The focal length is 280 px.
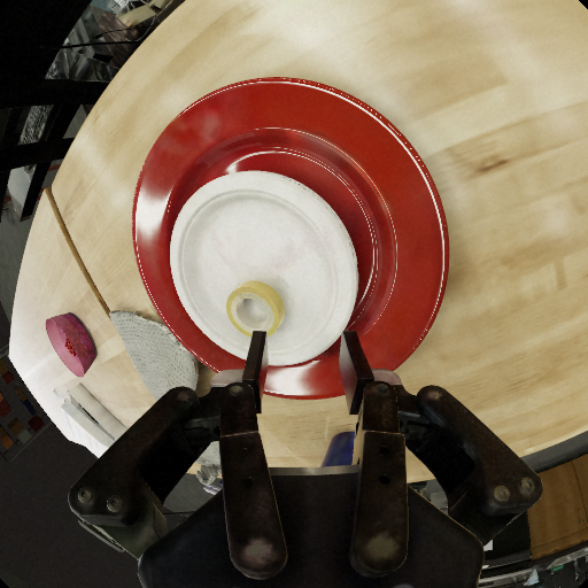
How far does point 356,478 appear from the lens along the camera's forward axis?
6.2 cm

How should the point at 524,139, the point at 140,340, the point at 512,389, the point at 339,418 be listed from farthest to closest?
the point at 140,340, the point at 339,418, the point at 512,389, the point at 524,139

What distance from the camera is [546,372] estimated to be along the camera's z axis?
0.596 ft

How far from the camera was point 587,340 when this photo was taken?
0.508ft

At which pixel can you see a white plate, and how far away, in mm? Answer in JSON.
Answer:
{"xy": [268, 238], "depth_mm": 198}

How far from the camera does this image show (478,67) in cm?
11.3

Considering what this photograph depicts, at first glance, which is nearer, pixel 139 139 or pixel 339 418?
pixel 139 139

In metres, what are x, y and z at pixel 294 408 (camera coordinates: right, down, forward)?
(0.001, 0.125, 0.291)

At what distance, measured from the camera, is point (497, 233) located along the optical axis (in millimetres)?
158

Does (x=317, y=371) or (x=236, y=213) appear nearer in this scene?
(x=236, y=213)

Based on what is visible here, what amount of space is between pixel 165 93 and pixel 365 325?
0.259 metres

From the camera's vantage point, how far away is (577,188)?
119mm

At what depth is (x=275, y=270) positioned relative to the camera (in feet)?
0.677

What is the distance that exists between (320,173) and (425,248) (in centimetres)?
8.5

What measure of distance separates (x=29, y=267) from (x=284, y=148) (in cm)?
58.1

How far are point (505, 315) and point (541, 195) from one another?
0.096m

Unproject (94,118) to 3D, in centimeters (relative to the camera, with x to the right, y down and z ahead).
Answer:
(-21.9, -19.3, 21.3)

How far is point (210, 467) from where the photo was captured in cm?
41.0

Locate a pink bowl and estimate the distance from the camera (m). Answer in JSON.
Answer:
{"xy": [70, 324], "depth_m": 0.351}
